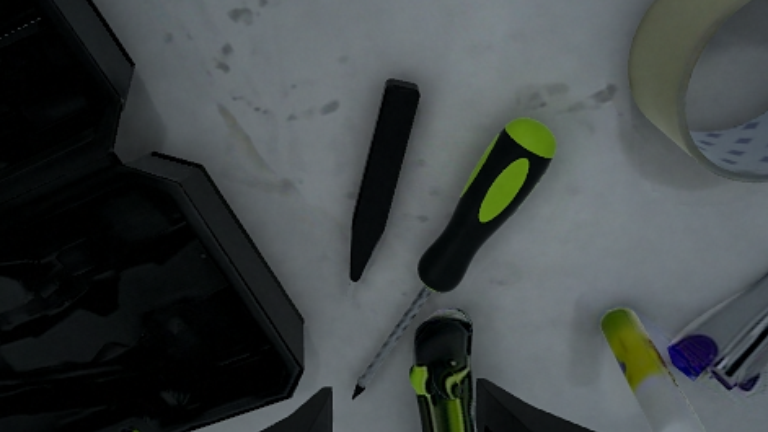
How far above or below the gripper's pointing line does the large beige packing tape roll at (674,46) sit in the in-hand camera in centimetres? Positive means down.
-10.5
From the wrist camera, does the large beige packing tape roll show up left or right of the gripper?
right
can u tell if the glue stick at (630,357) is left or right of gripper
right
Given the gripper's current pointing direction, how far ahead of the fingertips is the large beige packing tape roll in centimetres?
7.3
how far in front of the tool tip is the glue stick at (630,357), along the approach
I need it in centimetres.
11.1
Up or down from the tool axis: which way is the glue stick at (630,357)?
down
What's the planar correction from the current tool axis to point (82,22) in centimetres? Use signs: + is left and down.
+12.6, -11.5
